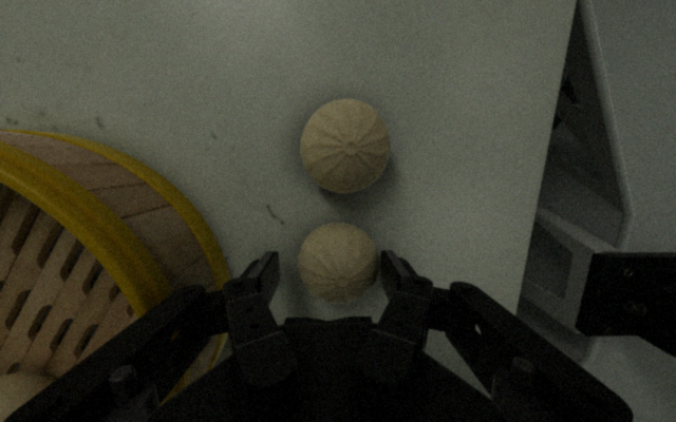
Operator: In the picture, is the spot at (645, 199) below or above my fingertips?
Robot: above
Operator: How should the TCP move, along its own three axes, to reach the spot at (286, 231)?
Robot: left 3.0 cm, up 1.8 cm and forward 1.6 cm
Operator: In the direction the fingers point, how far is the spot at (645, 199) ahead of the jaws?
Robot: 3.1 cm
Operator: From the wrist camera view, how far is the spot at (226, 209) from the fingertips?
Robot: 7.9 cm
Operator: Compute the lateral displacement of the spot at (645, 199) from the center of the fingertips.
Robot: right 24.2 cm
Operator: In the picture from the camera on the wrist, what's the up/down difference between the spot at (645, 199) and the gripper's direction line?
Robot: up 3.6 cm
